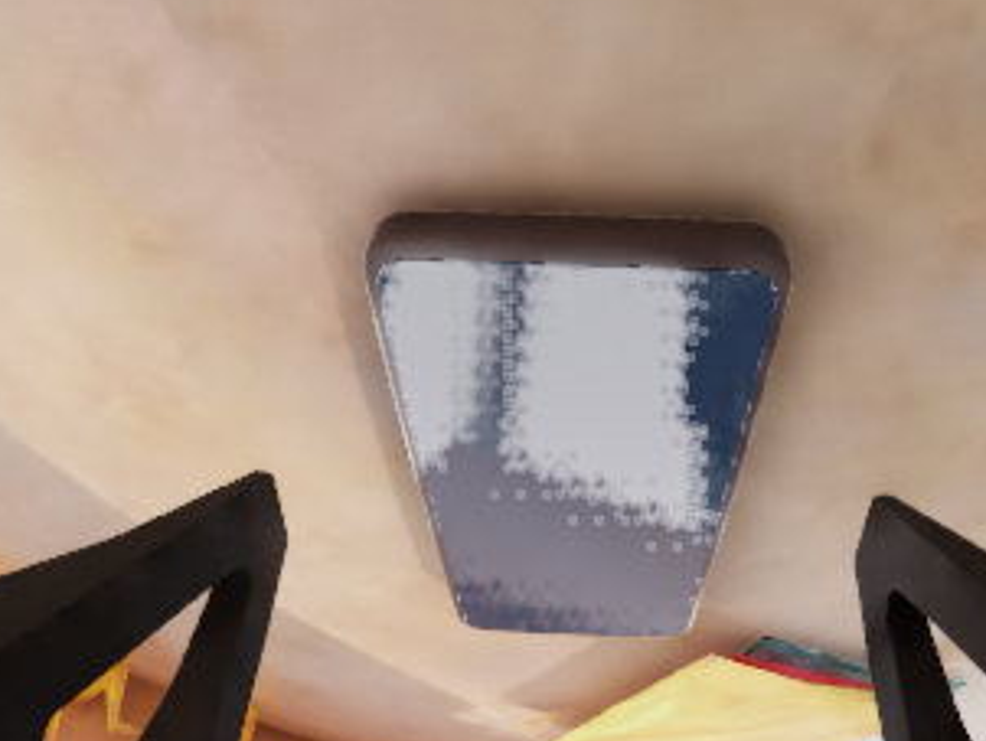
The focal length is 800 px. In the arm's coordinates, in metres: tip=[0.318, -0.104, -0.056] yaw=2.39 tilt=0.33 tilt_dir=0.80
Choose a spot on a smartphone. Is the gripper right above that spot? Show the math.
Smartphone: pixel (608, 370)
Spot straight below the gripper: (581, 319)
Offset right in the picture: about 0.005 m
Offset up in the picture: about -0.014 m
Picture right, in the arm's axes = (cos(yaw), sin(yaw)) = (cos(2.39), sin(2.39)) = (-0.731, 0.683)
Picture up, in the arm's axes = (-sin(yaw), cos(yaw)) = (-0.683, -0.731)
Move = offset right * picture right + offset up * picture up = 0.005 * (-0.731, 0.683) + (-0.014) * (-0.683, -0.731) = (0.006, 0.014) m
Goal = tip + move = (0.318, -0.104) + (0.006, 0.014) = (0.324, -0.090) m
Length of the move = sqrt(0.006^2 + 0.014^2) = 0.015 m
Lined up (within 0.02 m)? 0.015 < 0.02, so yes
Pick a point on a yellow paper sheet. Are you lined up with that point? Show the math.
Yellow paper sheet: pixel (755, 729)
Spot straight below the gripper: (581, 319)
Offset right in the picture: about 0.084 m
Offset up in the picture: about -0.262 m
Picture right, in the arm's axes = (cos(yaw), sin(yaw)) = (cos(2.39), sin(2.39)) = (-0.731, 0.683)
Picture up, in the arm's axes = (-sin(yaw), cos(yaw)) = (-0.683, -0.731)
Move = offset right * picture right + offset up * picture up = 0.084 * (-0.731, 0.683) + (-0.262) * (-0.683, -0.731) = (0.118, 0.249) m
Goal = tip + move = (0.318, -0.104) + (0.118, 0.249) = (0.436, 0.145) m
Length of the move = sqrt(0.118^2 + 0.249^2) = 0.276 m
Lined up (within 0.02 m)? 0.276 >= 0.02, so no
